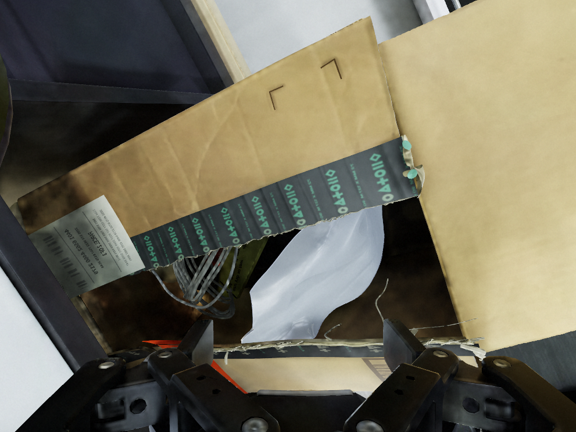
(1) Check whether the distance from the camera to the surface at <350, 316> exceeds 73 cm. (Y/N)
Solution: N.
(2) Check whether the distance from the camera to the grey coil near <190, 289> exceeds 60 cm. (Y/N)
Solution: N.
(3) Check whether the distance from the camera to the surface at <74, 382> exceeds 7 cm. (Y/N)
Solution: Y.
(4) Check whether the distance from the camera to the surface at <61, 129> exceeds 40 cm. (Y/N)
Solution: N.
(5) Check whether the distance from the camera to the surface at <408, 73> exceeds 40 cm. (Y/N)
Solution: N.
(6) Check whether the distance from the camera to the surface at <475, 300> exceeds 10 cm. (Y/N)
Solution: Y.
